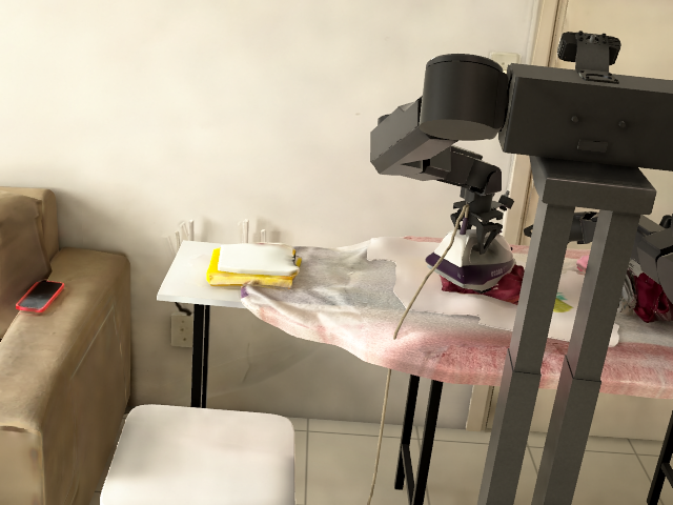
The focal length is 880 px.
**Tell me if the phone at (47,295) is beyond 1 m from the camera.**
yes

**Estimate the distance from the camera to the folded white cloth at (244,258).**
2.03 m

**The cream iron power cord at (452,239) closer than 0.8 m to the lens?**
no

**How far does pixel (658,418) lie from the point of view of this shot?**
2.84 m

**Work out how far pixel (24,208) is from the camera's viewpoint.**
2.33 m

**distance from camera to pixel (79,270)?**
2.42 m

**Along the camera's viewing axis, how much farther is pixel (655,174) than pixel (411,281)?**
0.43 m

